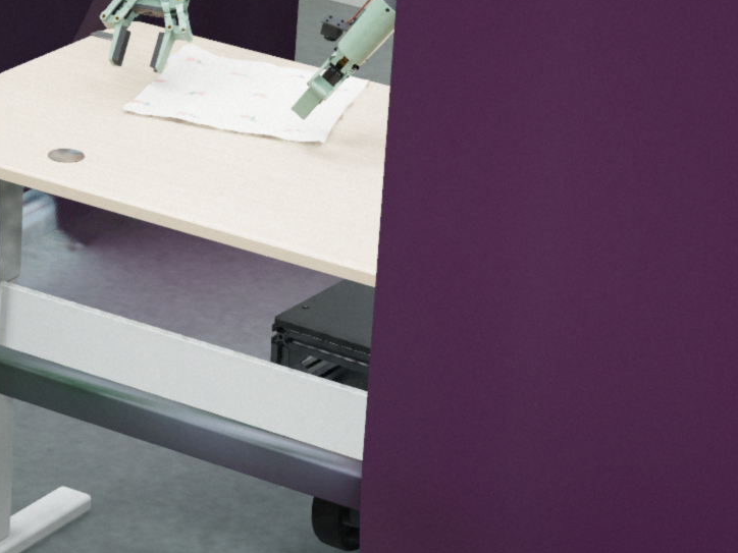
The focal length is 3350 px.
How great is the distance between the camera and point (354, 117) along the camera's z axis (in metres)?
4.46

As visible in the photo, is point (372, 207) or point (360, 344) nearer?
point (372, 207)

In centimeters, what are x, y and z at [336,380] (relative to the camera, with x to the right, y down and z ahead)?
(-4.5, 14.7, 474.2)

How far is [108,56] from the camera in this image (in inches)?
181.95

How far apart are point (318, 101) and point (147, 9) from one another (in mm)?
311

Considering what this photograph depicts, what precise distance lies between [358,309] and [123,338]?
1.250 feet

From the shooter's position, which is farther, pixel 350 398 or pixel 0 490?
pixel 0 490

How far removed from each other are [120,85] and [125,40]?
0.09 metres

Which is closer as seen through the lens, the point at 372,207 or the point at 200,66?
the point at 372,207

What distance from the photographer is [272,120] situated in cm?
441.4

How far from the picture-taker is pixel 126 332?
443.7 centimetres

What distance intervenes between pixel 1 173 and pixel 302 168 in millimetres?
381

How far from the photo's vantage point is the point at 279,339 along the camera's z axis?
461.9cm

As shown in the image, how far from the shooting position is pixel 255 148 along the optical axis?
170.29 inches

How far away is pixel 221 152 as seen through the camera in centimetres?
430.3

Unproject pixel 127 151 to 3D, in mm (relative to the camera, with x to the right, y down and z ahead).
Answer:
(-307, -160, 4283)

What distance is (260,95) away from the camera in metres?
4.50

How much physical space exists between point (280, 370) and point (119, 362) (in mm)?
255

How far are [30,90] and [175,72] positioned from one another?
21.3 centimetres

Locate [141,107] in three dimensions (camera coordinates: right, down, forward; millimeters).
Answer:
(-300, -223, 4425)

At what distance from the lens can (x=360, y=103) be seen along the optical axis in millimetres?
4513
